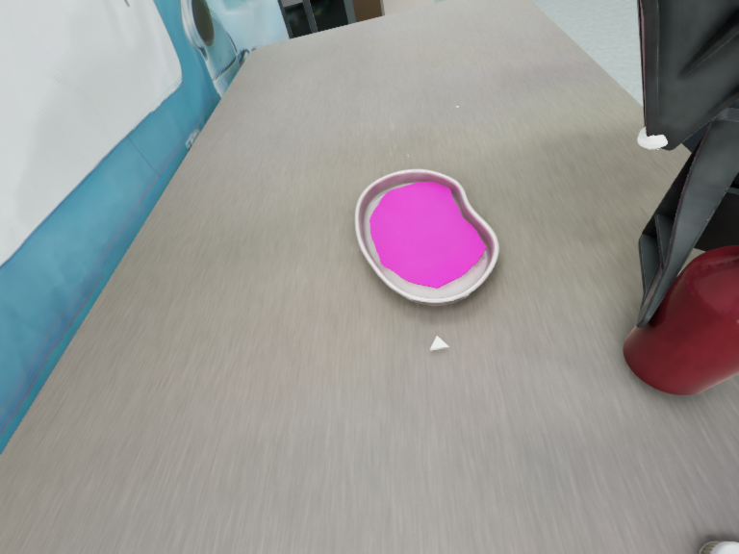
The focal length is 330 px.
Ranking the kidney shaped tray at column 456, row 291 and pixel column 255, row 278 by depth, the farther comes out as pixel column 255, row 278.
The depth of the pink sheet at column 447, row 244 is 34.4 cm.
The picture puts pixel column 267, row 537 at a depth of 22.4 cm.
The range from the camera to pixel column 67, row 404 is 32.3 cm.
